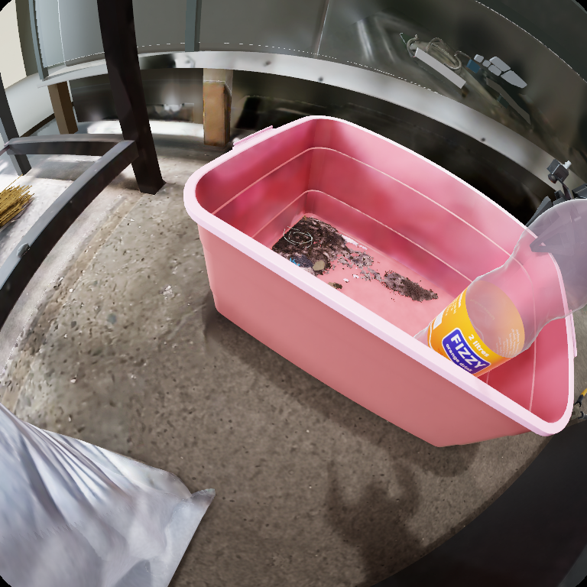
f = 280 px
From the lens, the pink plastic tub near 392,186 is about 43.9 centimetres away.
Of the two, the spot at 337,351 and the spot at 382,215, the one nearest the camera is the spot at 337,351.
Of the two, the spot at 157,516 and the spot at 227,208, the one nearest the camera is the spot at 157,516.
In camera coordinates, the spot at 215,251 has a depth of 27.1 centimetres.
From where the picture was taken, the spot at 144,509 is about 19.4 centimetres away.
